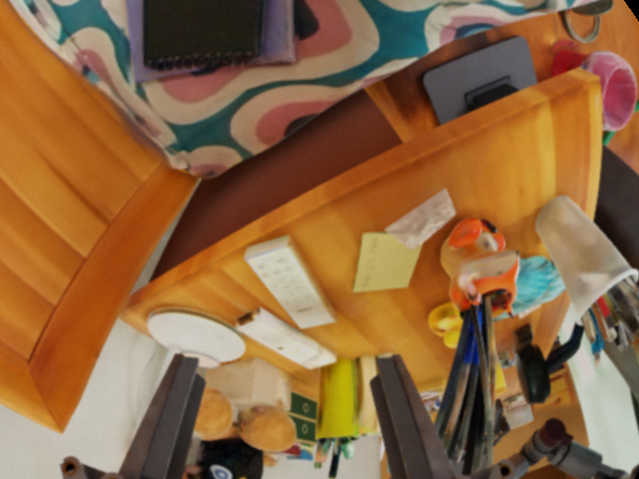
* **distance camera to the white remote control located at (276, 274):** 0.257 metres
* **the surface at (253, 29) camera depth:** 0.267 metres
* **the fox cup located at (486, 272) range from camera:** 0.193 metres
* **distance from camera to the white desk lamp located at (212, 336):** 0.341 metres
* **distance camera to the white cup located at (568, 249):** 0.181 metres
* **the surface at (300, 183) depth value:** 0.329 metres
